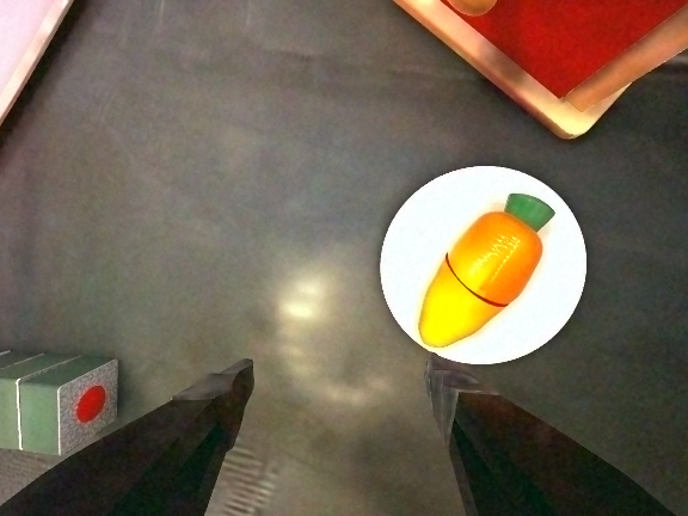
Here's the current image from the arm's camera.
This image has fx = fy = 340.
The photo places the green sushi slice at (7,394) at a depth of 17 cm.
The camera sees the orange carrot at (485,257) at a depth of 14 cm.
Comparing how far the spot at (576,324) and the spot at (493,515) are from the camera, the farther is the spot at (576,324).
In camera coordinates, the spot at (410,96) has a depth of 17 cm.
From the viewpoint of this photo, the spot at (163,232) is 19 cm away.
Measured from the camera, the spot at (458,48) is 16 cm away.
